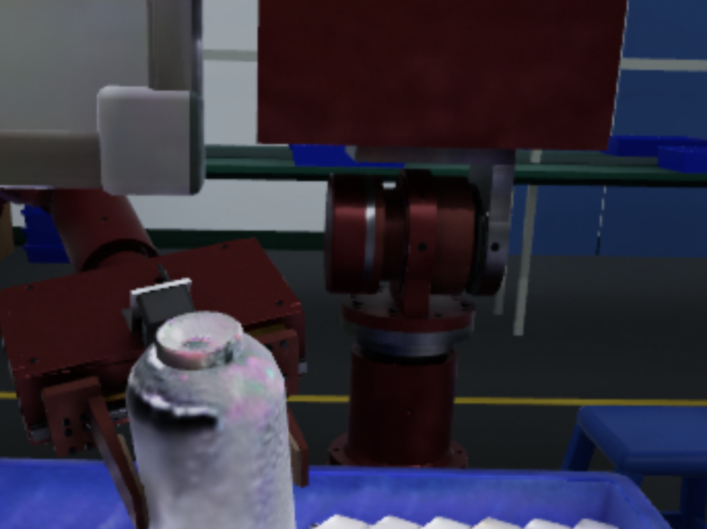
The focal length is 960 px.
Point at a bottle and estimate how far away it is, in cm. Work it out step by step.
Position in the image: (244, 486)
Edge pixels: (138, 470), (290, 454)
Apparent span = sqrt((290 - 138)^2 + (470 - 454)^2) = 153 px
Real span ≈ 6.3 cm
Distance from the camera = focal length * real span / apparent span = 960 * 6.3 / 153 = 39.5 cm
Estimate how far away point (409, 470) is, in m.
0.654
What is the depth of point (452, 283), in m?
0.849
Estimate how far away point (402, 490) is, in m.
0.650
